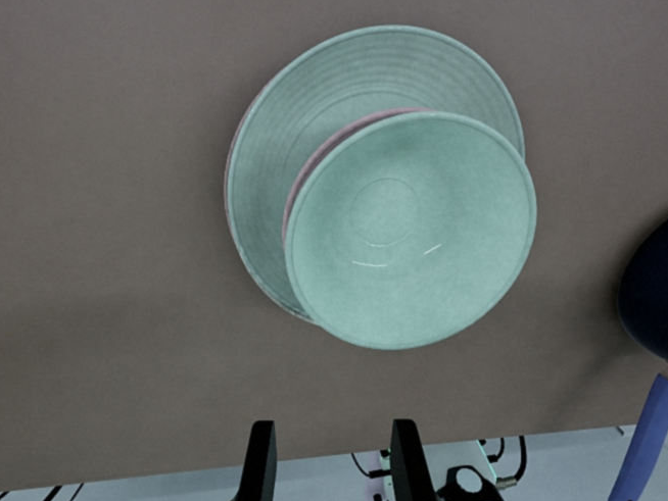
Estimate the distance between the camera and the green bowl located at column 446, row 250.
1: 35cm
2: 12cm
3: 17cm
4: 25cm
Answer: 4
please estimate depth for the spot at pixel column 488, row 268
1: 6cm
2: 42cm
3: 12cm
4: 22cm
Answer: 4
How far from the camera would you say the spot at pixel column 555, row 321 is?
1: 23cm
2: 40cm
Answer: 2
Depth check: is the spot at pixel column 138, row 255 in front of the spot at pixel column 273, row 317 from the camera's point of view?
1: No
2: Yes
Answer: 2
